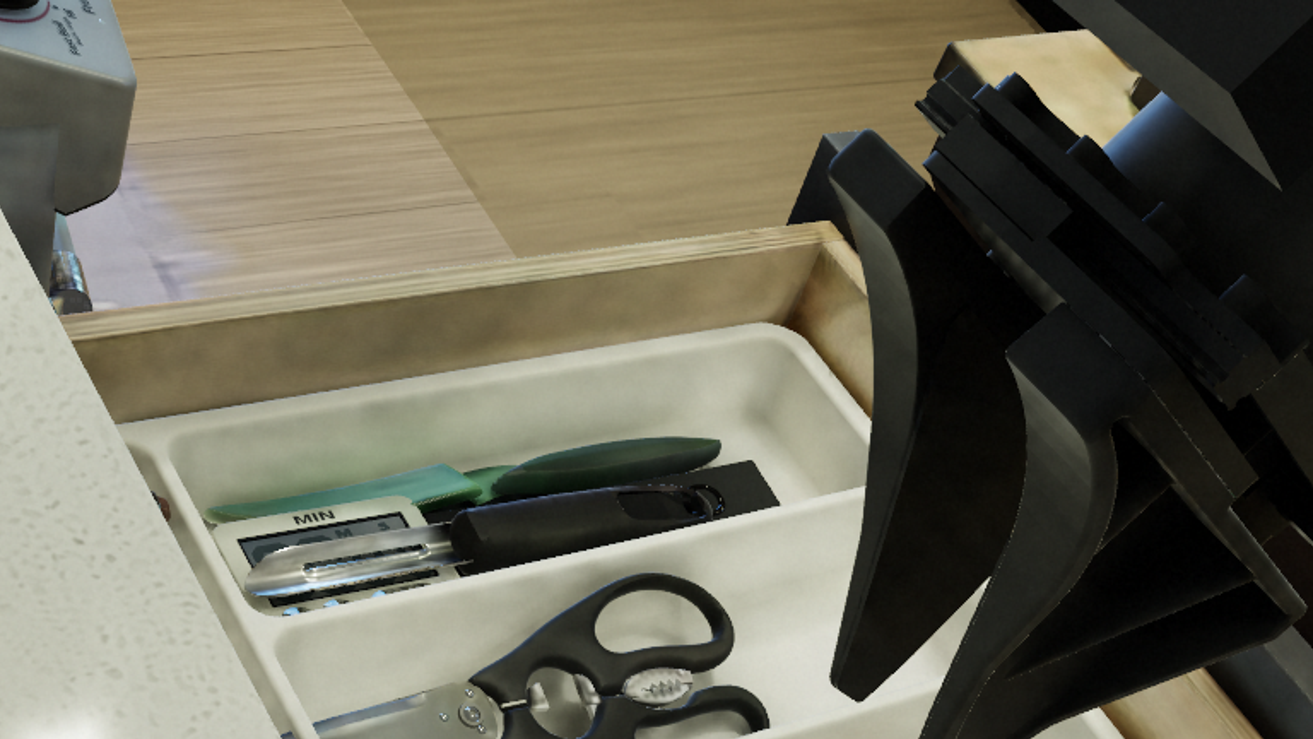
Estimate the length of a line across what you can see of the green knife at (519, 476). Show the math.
Physical span ≈ 20.9 cm
Opposite edges: (203, 518), (719, 450)
Span in pixels = √((719 − 203)² + (518 − 450)²) = 520 px
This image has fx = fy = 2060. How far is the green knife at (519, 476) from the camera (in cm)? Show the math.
Depth = focal length × physical span / span in pixels = 2060 × 20.9 / 520 = 82.8 cm
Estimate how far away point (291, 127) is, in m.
2.163
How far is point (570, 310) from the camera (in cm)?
78.1
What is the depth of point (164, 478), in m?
0.688
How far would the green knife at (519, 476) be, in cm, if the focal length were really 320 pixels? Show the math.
Depth = focal length × physical span / span in pixels = 320 × 20.9 / 520 = 12.9 cm
